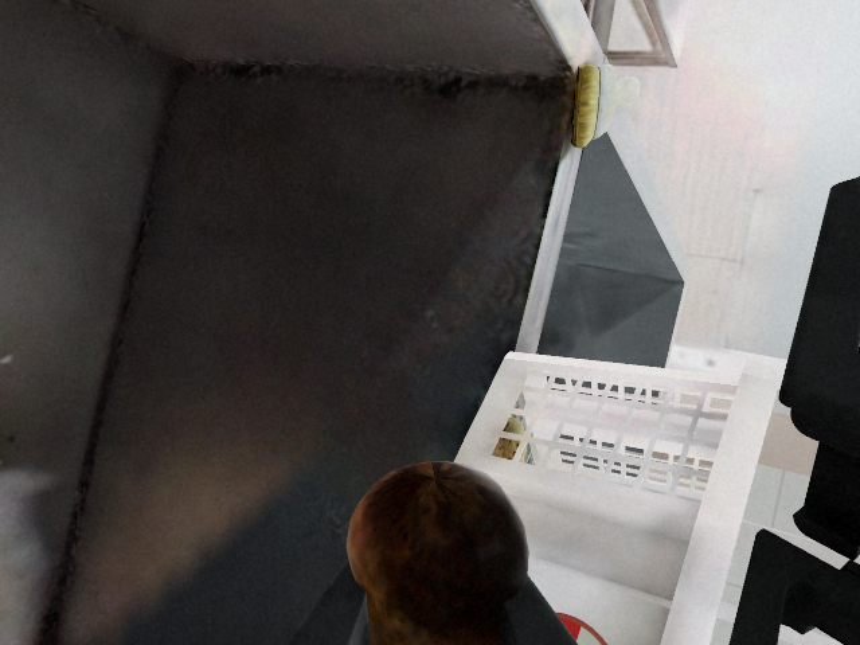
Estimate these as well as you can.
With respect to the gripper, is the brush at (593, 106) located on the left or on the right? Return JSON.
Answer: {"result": "right"}
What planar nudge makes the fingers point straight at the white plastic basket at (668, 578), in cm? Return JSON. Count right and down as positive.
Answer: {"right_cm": 12.2, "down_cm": 17.7}
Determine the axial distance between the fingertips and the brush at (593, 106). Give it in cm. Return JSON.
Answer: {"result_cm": 39.4}
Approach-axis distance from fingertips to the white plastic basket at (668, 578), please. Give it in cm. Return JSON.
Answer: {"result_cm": 17.6}
